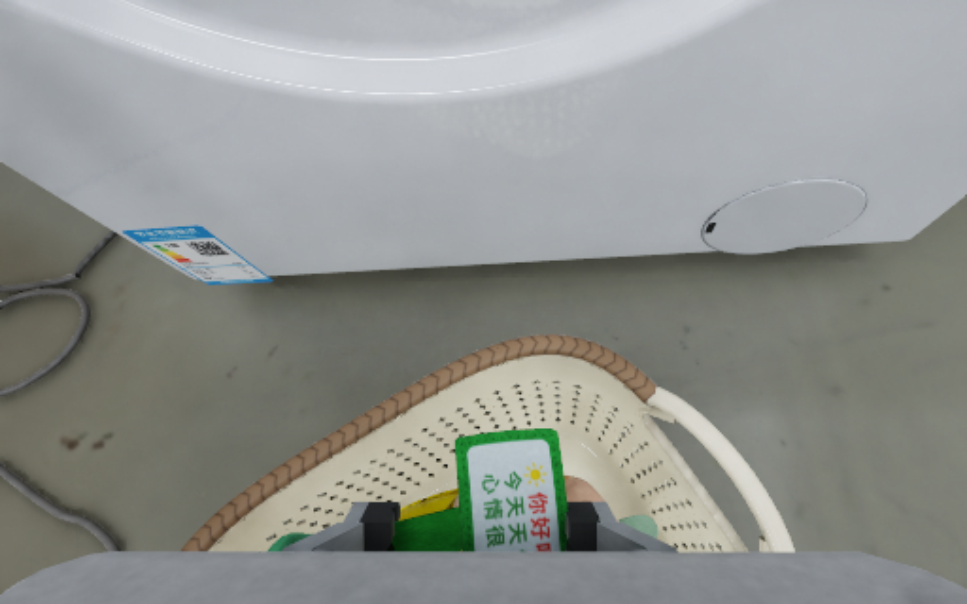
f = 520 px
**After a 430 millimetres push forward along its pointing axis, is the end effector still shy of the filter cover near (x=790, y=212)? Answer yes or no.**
No.

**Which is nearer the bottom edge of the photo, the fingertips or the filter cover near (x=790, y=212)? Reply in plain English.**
The fingertips are closer to the bottom edge than the filter cover near (x=790, y=212).

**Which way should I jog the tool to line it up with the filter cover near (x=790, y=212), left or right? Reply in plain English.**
From the hand's current position, the filter cover near (x=790, y=212) is to the right.

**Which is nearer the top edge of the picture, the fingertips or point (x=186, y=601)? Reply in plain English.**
The fingertips are nearer the top of the picture than point (x=186, y=601).

